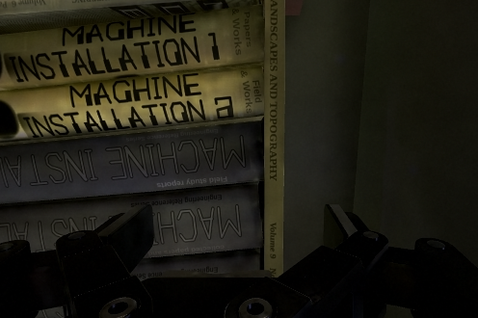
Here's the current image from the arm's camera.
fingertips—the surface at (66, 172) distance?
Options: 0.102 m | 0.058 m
0.102 m
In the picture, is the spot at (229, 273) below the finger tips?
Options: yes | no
yes
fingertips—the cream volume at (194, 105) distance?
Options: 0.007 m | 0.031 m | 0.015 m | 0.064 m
0.064 m
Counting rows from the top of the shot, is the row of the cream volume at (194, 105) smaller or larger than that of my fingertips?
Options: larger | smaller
smaller
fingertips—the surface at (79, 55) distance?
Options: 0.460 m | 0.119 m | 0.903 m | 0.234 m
0.119 m
